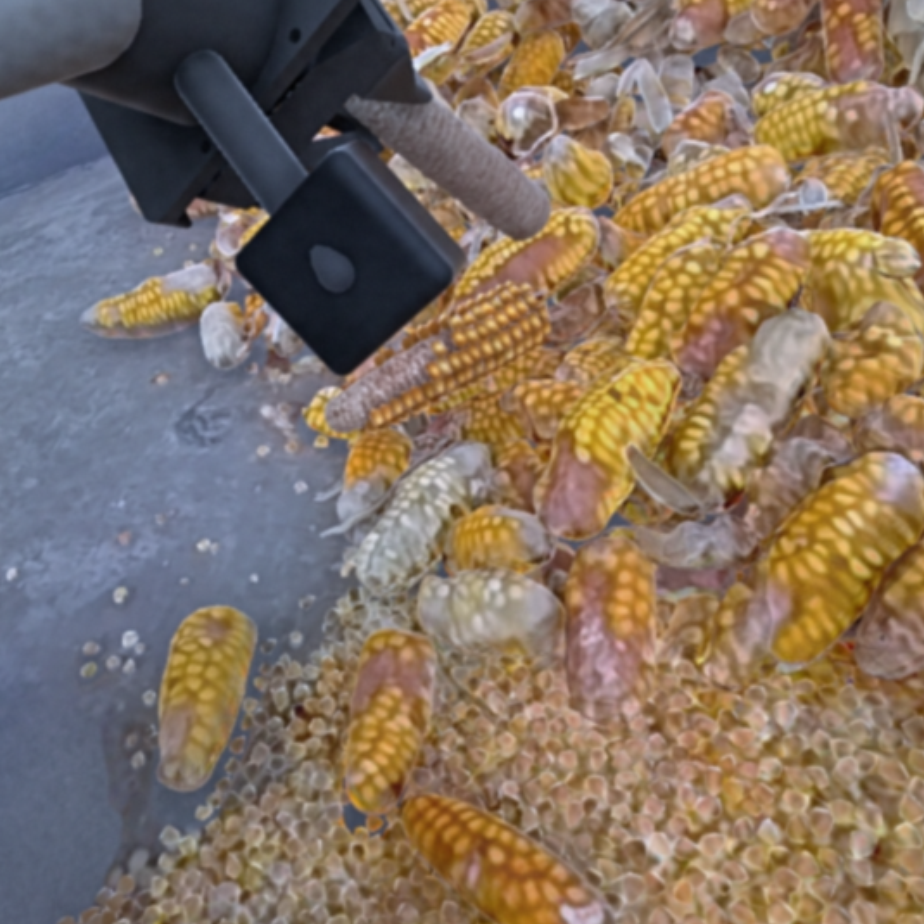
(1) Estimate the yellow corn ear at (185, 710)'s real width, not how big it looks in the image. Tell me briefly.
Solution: Something like 3.5 cm.
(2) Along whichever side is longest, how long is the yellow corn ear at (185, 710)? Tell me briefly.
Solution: Roughly 7.9 cm.
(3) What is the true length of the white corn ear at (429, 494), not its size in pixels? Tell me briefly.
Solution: I'd put the white corn ear at (429, 494) at 8.8 cm.
